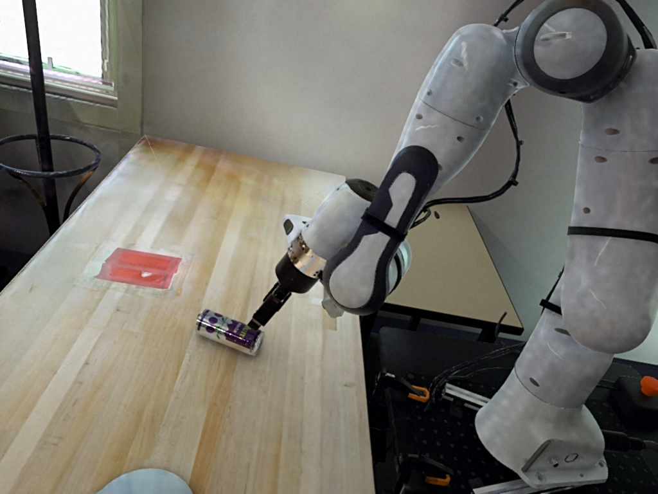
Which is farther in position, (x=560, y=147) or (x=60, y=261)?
(x=560, y=147)

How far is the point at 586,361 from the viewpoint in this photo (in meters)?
0.695

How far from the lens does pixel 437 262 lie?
149.1 cm

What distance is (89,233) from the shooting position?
3.995 feet

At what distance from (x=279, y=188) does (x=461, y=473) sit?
1094mm

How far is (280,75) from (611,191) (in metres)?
1.319

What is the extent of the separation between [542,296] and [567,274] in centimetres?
166.9

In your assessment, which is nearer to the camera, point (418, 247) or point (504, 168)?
point (418, 247)

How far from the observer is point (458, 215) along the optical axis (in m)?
1.819

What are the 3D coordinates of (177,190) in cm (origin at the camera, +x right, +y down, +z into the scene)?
(-46.3, -17.4, 150.1)

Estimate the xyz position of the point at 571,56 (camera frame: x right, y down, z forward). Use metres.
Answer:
(0.250, -0.195, 0.505)

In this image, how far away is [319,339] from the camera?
3.521 feet

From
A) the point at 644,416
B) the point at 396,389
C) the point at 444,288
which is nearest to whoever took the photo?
the point at 396,389

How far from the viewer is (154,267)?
115.8 centimetres

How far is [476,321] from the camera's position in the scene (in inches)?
50.50

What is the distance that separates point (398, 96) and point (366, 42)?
0.703 feet

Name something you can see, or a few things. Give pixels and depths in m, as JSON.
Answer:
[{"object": "soda can", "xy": [249, 345], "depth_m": 0.962}, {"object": "black stand", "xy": [51, 176], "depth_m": 1.475}]

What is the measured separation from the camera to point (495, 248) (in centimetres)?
204.6
